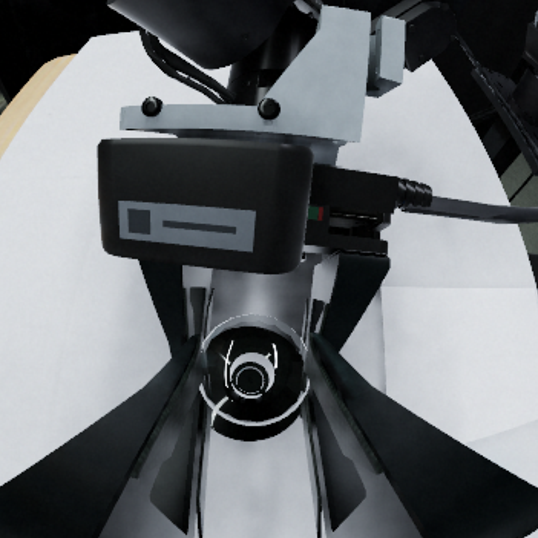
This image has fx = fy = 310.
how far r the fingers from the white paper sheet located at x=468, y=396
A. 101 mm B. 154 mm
B.
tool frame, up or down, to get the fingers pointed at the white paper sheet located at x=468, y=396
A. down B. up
A.
